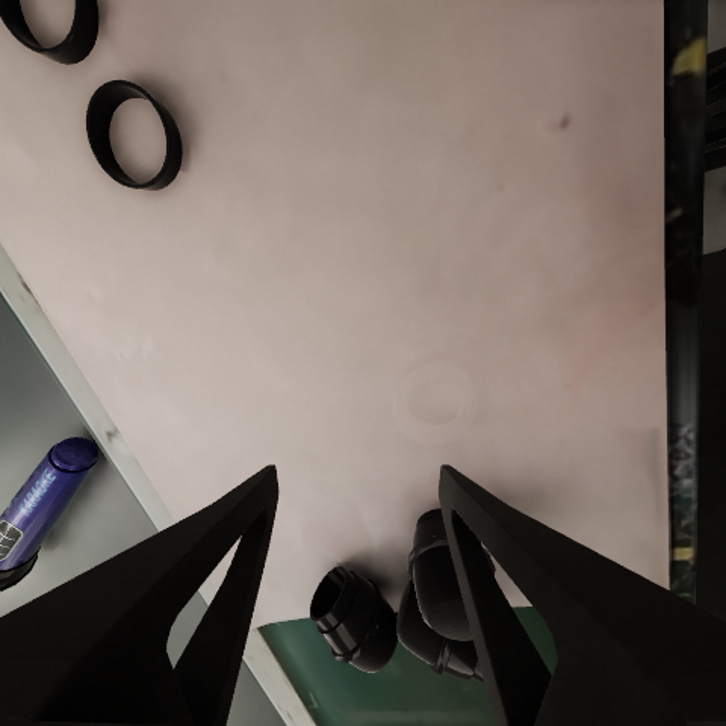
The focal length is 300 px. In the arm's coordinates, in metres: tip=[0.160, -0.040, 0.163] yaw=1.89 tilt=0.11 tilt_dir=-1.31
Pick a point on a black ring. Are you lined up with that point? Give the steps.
Black ring: pixel (80, 35)
Spot straight below the gripper: (371, 390)
Gap right in the image: about -0.131 m
Gap up in the image: about 0.175 m
Image right, in the arm's axes = (cos(yaw), sin(yaw)) = (cos(1.89), sin(1.89)) = (-0.314, 0.949)
Image up, in the arm's axes = (-sin(yaw), cos(yaw)) = (-0.949, -0.314)
Move = gap right * image right + gap up * image up = -0.131 * (-0.314, 0.949) + 0.175 * (-0.949, -0.314) = (-0.125, -0.179) m
New position = tip + move = (0.160, -0.040) + (-0.125, -0.179) = (0.035, -0.219) m
Length of the move = sqrt((-0.125)^2 + (-0.179)^2) = 0.218 m
Lined up (within 0.02 m)? 0.218 >= 0.02, so no
